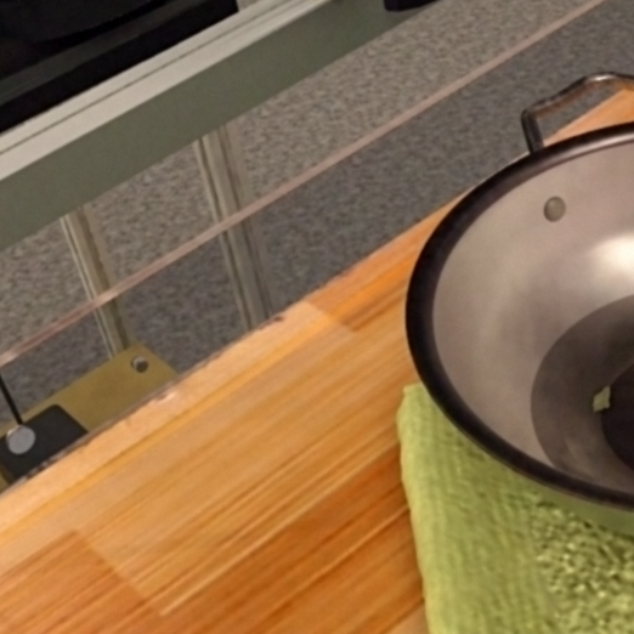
Question: In this image, which is closer: pixel (x=218, y=541) or pixel (x=363, y=278)?
Answer: Pixel (x=218, y=541).

Question: Estimate the camera's range to pixel (x=482, y=267).
Answer: 246 mm.

Question: Find the distance between pixel (x=344, y=78) and the camera.
Answer: 1568 mm.

Question: what's the real distance pixel (x=482, y=267) to pixel (x=218, y=541)
Answer: 68 mm.

